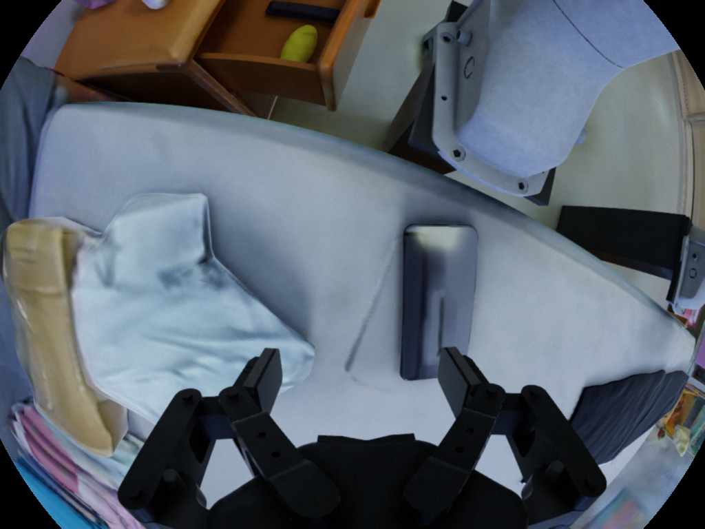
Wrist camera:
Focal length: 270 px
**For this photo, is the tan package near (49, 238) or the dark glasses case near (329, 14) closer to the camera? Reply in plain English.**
In the depth comparison of the tan package near (49, 238) and the dark glasses case near (329, 14), the closer one is the tan package.

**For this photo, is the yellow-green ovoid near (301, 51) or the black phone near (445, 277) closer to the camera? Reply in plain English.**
In the depth comparison of the yellow-green ovoid near (301, 51) and the black phone near (445, 277), the closer one is the black phone.

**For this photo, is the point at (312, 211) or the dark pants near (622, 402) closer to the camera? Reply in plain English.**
In the depth comparison of the point at (312, 211) and the dark pants near (622, 402), the closer one is the point at (312, 211).

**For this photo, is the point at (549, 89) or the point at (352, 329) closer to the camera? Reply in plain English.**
In the depth comparison of the point at (549, 89) and the point at (352, 329), the closer one is the point at (549, 89).

